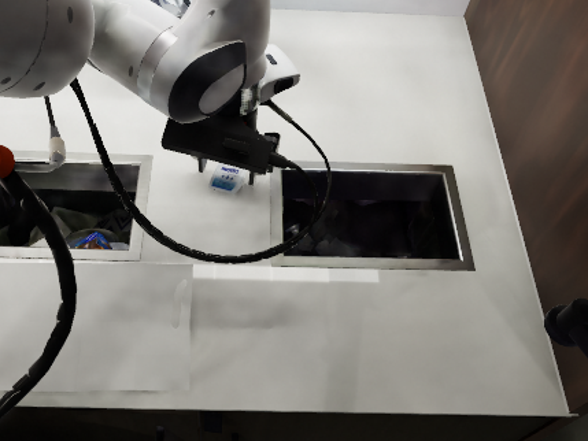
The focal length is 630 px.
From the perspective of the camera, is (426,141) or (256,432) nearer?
(256,432)

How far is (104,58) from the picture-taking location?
658mm

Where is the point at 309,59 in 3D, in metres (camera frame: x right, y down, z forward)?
(0.026, -0.283, 1.113)

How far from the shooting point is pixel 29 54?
410 mm

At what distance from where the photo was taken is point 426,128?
3.457 ft

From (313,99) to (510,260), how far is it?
1.321 ft

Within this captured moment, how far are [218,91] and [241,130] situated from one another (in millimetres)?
108

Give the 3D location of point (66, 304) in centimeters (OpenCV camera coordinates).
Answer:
(-13.7, 5.1, 37.3)

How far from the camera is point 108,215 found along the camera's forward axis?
1.202 metres

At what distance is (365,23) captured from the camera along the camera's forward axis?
1.179m

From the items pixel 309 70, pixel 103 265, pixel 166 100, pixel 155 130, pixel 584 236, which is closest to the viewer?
pixel 166 100

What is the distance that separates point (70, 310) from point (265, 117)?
69.6 centimetres

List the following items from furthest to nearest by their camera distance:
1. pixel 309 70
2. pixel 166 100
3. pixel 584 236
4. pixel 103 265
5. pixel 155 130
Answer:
1. pixel 309 70
2. pixel 155 130
3. pixel 103 265
4. pixel 584 236
5. pixel 166 100

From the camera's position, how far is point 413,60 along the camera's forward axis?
44.78 inches

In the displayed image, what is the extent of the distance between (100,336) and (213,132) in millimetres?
300

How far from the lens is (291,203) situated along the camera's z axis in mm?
1385

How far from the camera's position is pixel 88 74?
1041 mm

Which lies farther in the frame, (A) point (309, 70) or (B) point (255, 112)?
(A) point (309, 70)

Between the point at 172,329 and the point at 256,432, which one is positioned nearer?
the point at 172,329

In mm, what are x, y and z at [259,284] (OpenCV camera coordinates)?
(-47, 87, 865)

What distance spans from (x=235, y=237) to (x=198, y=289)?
97 millimetres

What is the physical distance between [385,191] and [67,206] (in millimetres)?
637

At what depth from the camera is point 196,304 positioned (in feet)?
2.750
